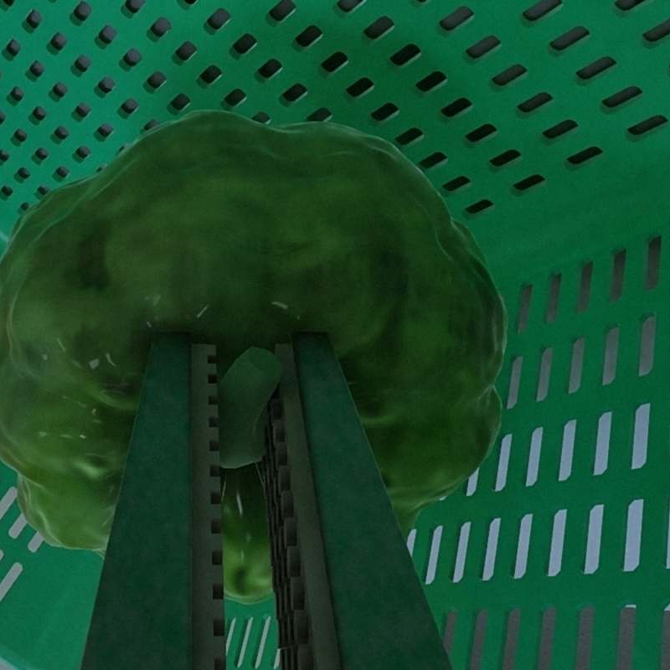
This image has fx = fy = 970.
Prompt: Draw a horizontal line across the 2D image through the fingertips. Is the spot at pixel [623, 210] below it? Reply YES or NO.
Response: NO.

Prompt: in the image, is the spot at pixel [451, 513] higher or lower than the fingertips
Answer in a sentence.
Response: The spot at pixel [451, 513] is lower in the image.

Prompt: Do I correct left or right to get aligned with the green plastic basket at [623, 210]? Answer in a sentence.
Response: To line up with the green plastic basket, the gripper must shift right.

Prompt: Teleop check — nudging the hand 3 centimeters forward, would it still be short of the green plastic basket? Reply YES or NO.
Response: YES

